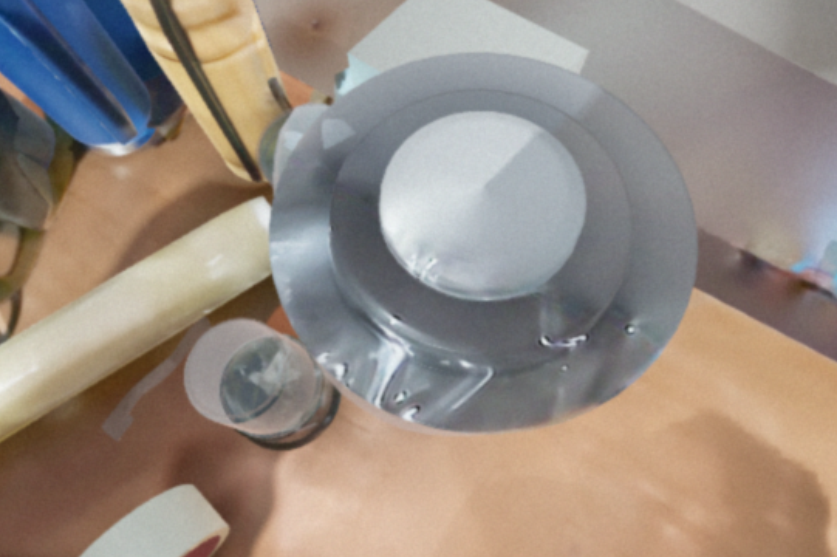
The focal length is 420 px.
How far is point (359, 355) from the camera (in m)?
0.134
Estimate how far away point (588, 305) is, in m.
0.125
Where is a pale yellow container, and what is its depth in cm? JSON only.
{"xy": [243, 81], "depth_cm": 32.9}
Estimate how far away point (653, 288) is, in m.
0.135
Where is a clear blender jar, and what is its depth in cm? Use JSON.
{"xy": [392, 268], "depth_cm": 13.4}
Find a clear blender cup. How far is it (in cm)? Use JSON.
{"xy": [274, 367], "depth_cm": 27.6}
